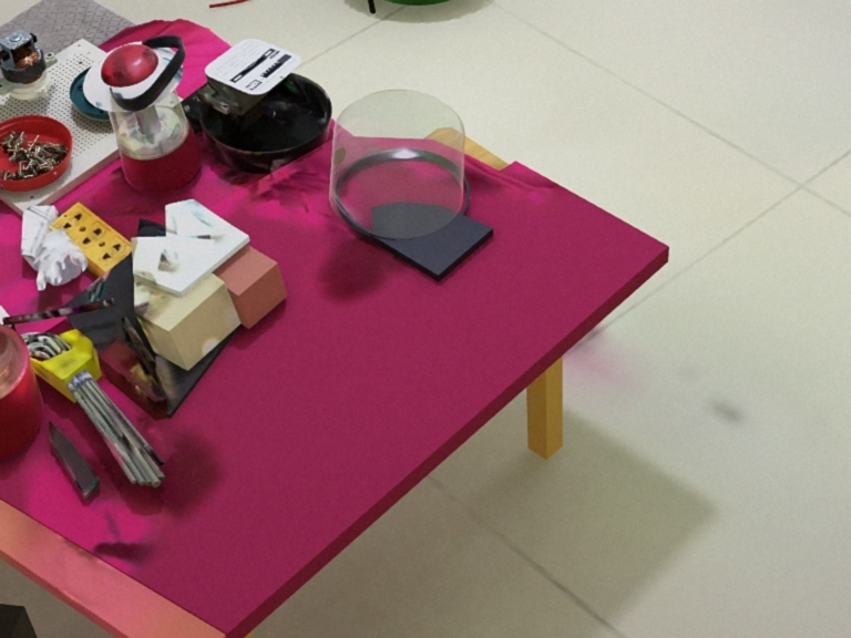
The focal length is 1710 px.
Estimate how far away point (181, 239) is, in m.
2.066
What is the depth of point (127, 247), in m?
2.182
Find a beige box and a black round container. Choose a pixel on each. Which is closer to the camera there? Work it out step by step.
Beige box: pixel (201, 306), depth: about 200.5 cm
Black round container: pixel (267, 125), depth: about 236.1 cm
Depths: 200.5 < 236.1
Answer: beige box
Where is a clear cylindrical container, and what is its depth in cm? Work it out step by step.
Pixel: (391, 144)
Opposite edges: (376, 92), (428, 275)
Size in the image = sqrt((428 - 376)^2 + (275 - 92)^2) = 190 px
Physical size: about 24.9 cm
Depth = focal length * physical size / size in the image = 1710 * 24.9 / 190 = 224.1 cm
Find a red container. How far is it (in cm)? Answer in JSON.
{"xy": [16, 429], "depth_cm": 193.6}
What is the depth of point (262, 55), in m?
2.282
